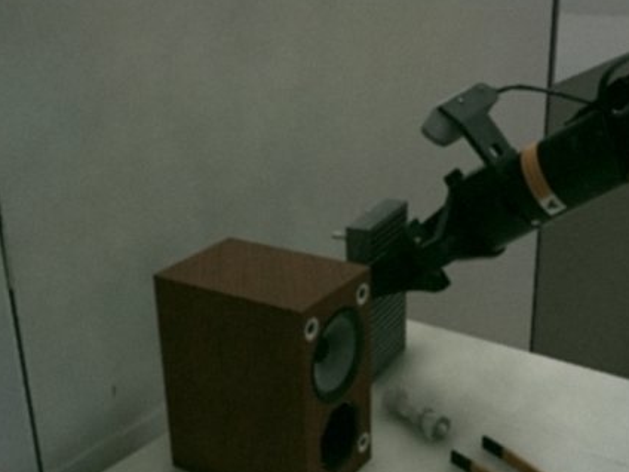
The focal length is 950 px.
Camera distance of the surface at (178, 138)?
726 mm

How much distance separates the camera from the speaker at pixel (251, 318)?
598 mm

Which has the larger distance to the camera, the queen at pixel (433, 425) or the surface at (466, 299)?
the surface at (466, 299)

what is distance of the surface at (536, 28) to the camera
1200 mm

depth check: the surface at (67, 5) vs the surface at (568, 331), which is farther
the surface at (568, 331)

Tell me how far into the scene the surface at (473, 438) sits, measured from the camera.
715 mm

